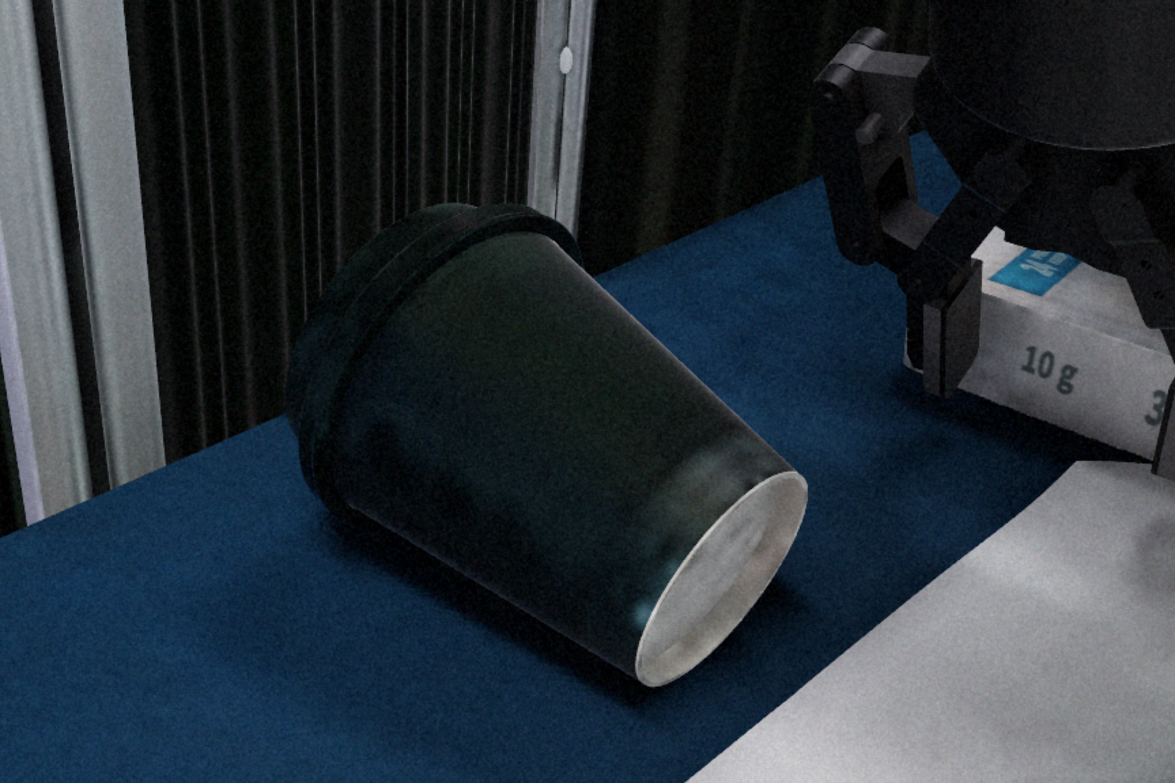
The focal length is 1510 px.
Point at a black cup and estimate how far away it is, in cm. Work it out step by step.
Pixel: (468, 401)
Endpoints: (383, 327), (768, 584)
Span in pixels = sqrt((768 - 383)^2 + (584 - 327)^2) = 463 px
True span ≈ 11.0 cm
Depth = focal length * true span / span in pixels = 1510 * 11.0 / 463 = 35.9 cm
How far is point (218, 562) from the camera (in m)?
0.376
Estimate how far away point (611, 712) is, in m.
0.337
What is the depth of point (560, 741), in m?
0.328
